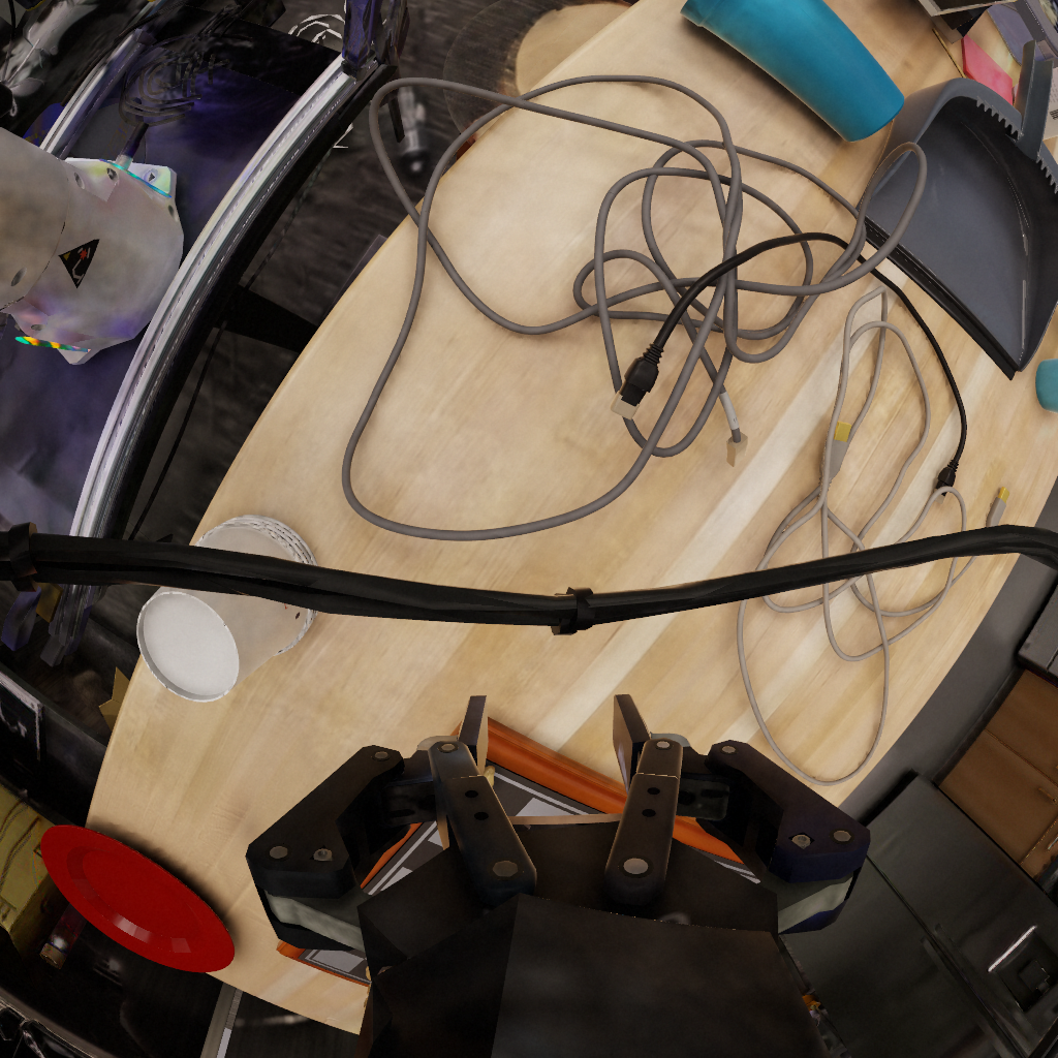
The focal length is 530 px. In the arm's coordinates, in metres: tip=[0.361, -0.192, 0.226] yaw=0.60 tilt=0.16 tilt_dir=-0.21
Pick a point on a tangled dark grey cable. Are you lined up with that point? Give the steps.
Tangled dark grey cable: pixel (729, 234)
Going straight down, the gripper lands at: (517, 590)
Error right in the image ≈ 0.099 m
Error up in the image ≈ 0.203 m
Image right, in the arm's axes = (cos(yaw), sin(yaw)) = (cos(0.60), sin(0.60)) = (0.825, 0.565)
Image up, in the arm's axes = (-sin(yaw), cos(yaw)) = (-0.565, 0.825)
Move = error right × image right + error up × image up = 0.099 × (0.825, 0.565) + 0.203 × (-0.565, 0.825) = (-0.033, 0.223) m
Target = tip + move = (0.361, -0.192) + (-0.033, 0.223) = (0.328, 0.031) m
Distance to move = √((-0.033)² + 0.223²) = 0.225 m
Lined up (within 0.02 m)? 0.225 ≥ 0.02, so no
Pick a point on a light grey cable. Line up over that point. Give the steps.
Light grey cable: pixel (839, 432)
Going straight down, the gripper lands at: (517, 590)
Error right in the image ≈ 0.213 m
Error up in the image ≈ 0.104 m
Image right, in the arm's axes = (cos(yaw), sin(yaw)) = (cos(0.60), sin(0.60)) = (0.825, 0.565)
Image up, in the arm's axes = (-sin(yaw), cos(yaw)) = (-0.565, 0.825)
Move = error right × image right + error up × image up = 0.213 × (0.825, 0.565) + 0.104 × (-0.565, 0.825) = (0.117, 0.206) m
Target = tip + move = (0.361, -0.192) + (0.117, 0.206) = (0.478, 0.014) m
Distance to move = √(0.117² + 0.206²) = 0.237 m
Lined up before moving (within 0.02 m)? 0.237 ≥ 0.02, so no
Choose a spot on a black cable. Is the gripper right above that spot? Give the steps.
Black cable: pixel (628, 406)
Going straight down, the gripper lands at: (517, 590)
Error right in the image ≈ 0.048 m
Error up in the image ≈ 0.113 m
Image right, in the arm's axes = (cos(yaw), sin(yaw)) = (cos(0.60), sin(0.60)) = (0.825, 0.565)
Image up, in the arm's axes = (-sin(yaw), cos(yaw)) = (-0.565, 0.825)
Move = error right × image right + error up × image up = 0.048 × (0.825, 0.565) + 0.113 × (-0.565, 0.825) = (-0.024, 0.120) m
Target = tip + move = (0.361, -0.192) + (-0.024, 0.120) = (0.337, -0.072) m
Distance to move = √((-0.024)² + 0.120²) = 0.122 m
Lined up (within 0.02 m)? 0.122 ≥ 0.02, so no
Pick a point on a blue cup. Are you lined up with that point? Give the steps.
Blue cup: pixel (801, 42)
Going straight down, the gripper lands at: (517, 590)
Error right in the image ≈ 0.172 m
Error up in the image ≈ 0.363 m
Image right, in the arm's axes = (cos(yaw), sin(yaw)) = (cos(0.60), sin(0.60)) = (0.825, 0.565)
Image up, in the arm's axes = (-sin(yaw), cos(yaw)) = (-0.565, 0.825)
Move = error right × image right + error up × image up = 0.172 × (0.825, 0.565) + 0.363 × (-0.565, 0.825) = (-0.063, 0.397) m
Target = tip + move = (0.361, -0.192) + (-0.063, 0.397) = (0.298, 0.205) m
Distance to move = √((-0.063)² + 0.397²) = 0.402 m
Lined up (within 0.02 m)? 0.402 ≥ 0.02, so no
